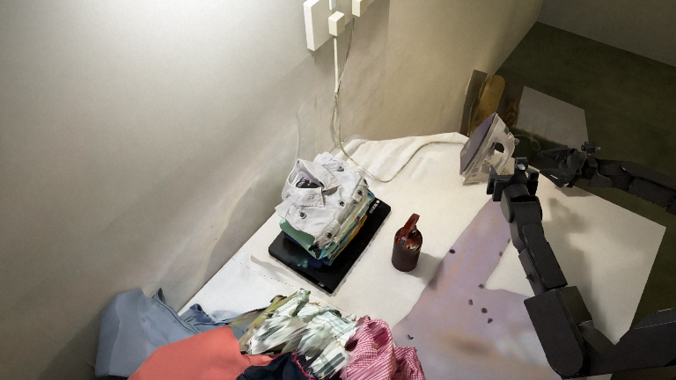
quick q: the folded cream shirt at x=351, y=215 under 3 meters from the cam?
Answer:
Yes
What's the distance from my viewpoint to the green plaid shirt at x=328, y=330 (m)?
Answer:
Approx. 0.885 meters
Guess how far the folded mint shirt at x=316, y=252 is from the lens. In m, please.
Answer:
Approx. 1.180 meters
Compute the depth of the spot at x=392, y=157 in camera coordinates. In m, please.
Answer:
Approx. 1.511 meters
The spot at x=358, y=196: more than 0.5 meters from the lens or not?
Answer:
Yes
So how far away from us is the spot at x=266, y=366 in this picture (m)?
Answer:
Approx. 0.834 meters
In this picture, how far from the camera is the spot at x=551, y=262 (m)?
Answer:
Approx. 1.033 meters
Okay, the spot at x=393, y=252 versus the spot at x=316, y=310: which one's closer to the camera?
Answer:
The spot at x=316, y=310
